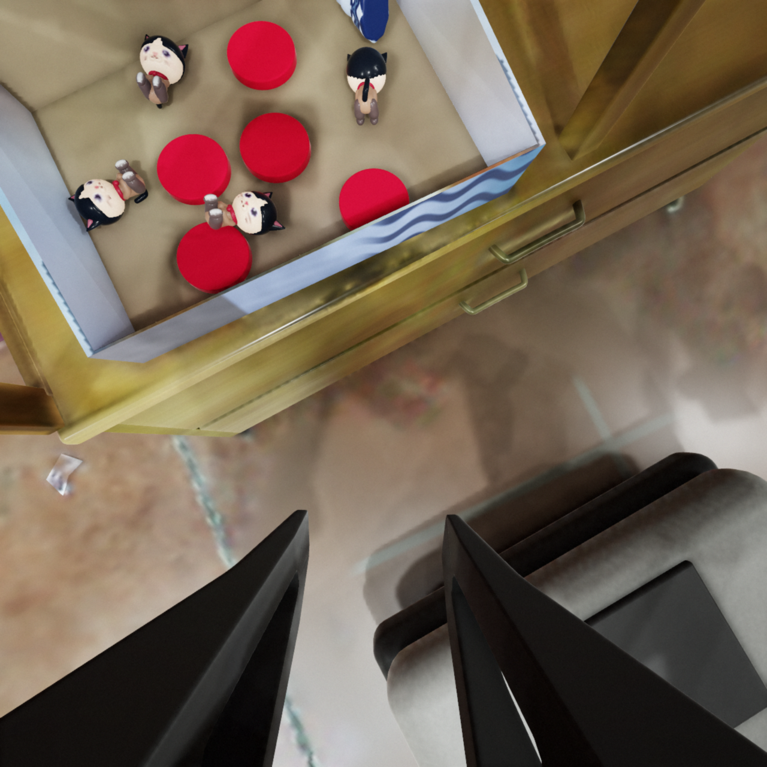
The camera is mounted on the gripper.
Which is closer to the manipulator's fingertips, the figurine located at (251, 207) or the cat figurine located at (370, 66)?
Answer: The figurine.
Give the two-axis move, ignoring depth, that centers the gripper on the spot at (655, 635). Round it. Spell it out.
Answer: Right: twenty-six centimetres, then down: thirty-one centimetres.
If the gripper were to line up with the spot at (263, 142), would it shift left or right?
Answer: Left.
